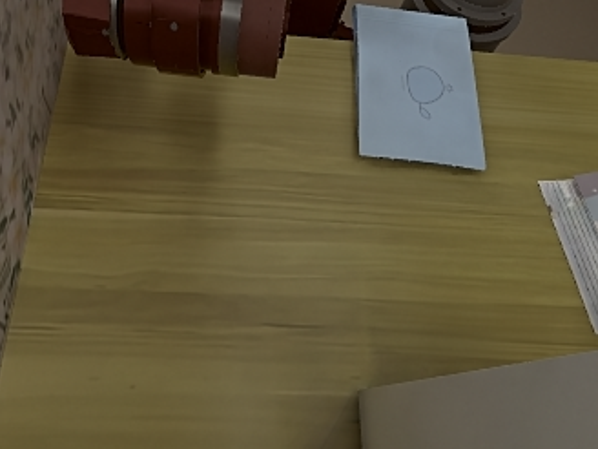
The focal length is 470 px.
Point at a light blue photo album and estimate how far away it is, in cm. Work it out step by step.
Pixel: (402, 108)
Edge pixels: (355, 90), (475, 83)
Size in pixels = sqrt((475 - 355)^2 + (90 - 83)^2) = 120 px
Physical size ≈ 15.0 cm
Distance from the camera = focal length * physical size / size in pixels = 470 * 15.0 / 120 = 58.8 cm
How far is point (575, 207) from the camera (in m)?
0.523
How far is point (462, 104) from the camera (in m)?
0.558
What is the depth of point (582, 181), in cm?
52.7
